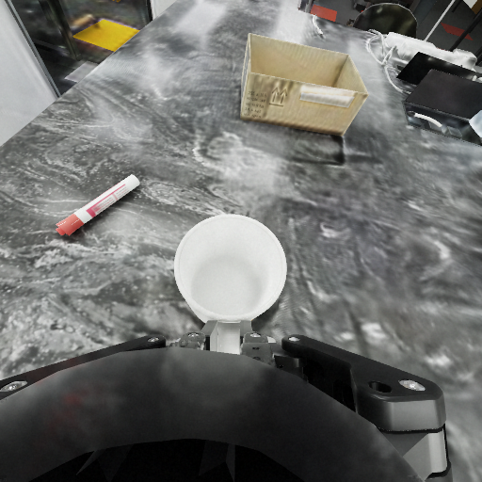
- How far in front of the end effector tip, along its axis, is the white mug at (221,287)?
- about 99 millimeters
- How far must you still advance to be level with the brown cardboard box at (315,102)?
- about 221 millimeters
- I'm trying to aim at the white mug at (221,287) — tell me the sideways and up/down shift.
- left: 14 millimeters, then up: 23 millimeters
